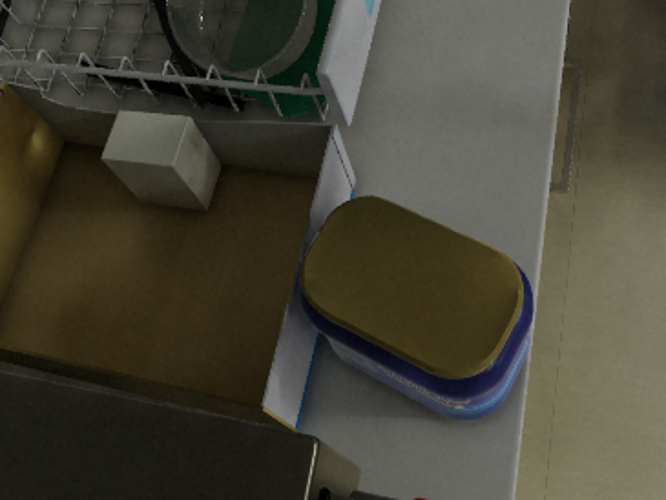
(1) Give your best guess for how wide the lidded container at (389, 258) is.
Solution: around 19.4 centimeters
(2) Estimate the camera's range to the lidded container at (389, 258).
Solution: around 58.7 centimeters
